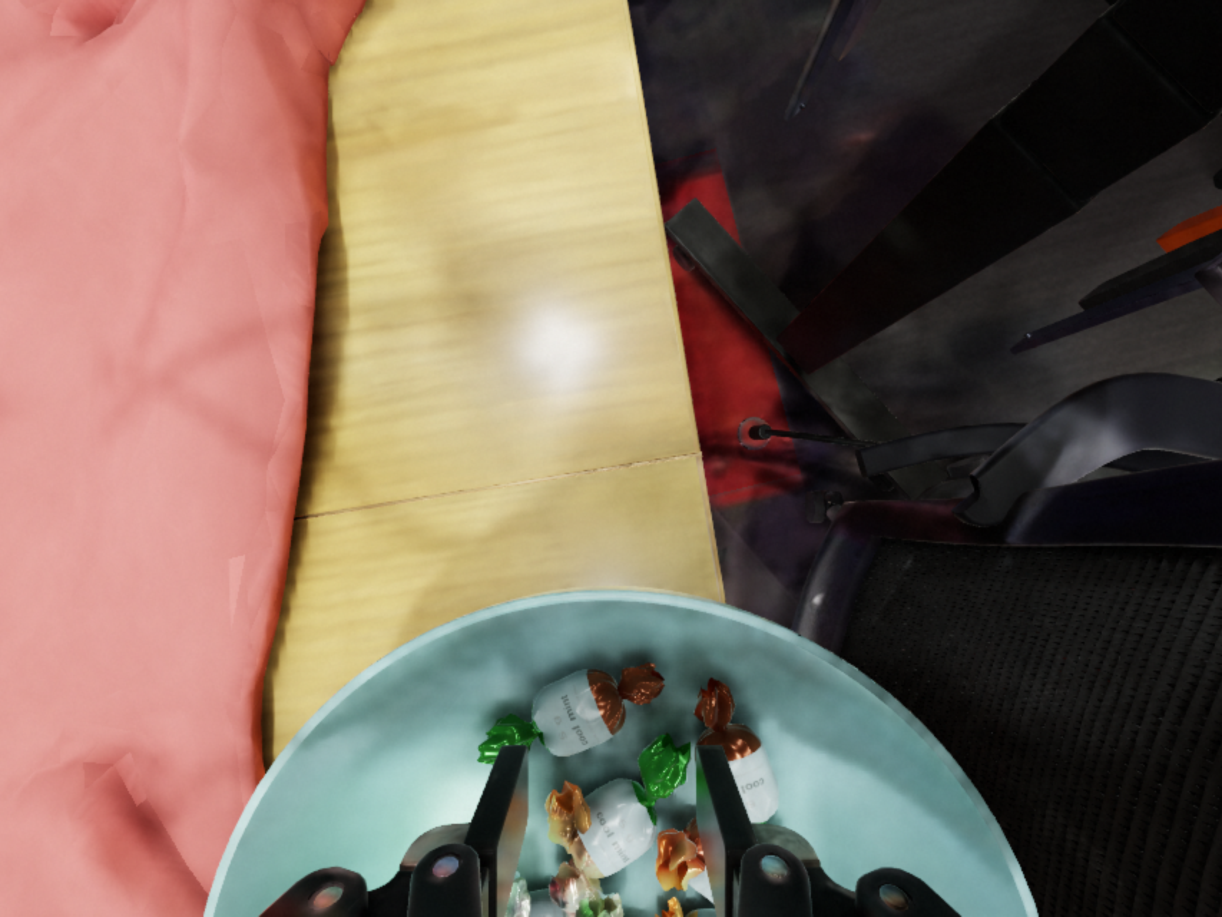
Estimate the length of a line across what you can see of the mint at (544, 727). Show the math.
Real size ~ 6.2 cm
Endpoints: (477, 759), (660, 674)
Apparent size = sqrt((660 - 477)**2 + (759 - 674)**2) = 202 px
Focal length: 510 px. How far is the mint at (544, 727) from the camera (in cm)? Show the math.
Depth = focal length * real size / apparent size = 510 * 6.2 / 202 = 15.7 cm
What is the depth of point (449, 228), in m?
0.18
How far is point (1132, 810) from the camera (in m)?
0.21
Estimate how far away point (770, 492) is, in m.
0.90
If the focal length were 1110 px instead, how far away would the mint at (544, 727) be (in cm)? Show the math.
Depth = focal length * real size / apparent size = 1110 * 6.2 / 202 = 34.1 cm
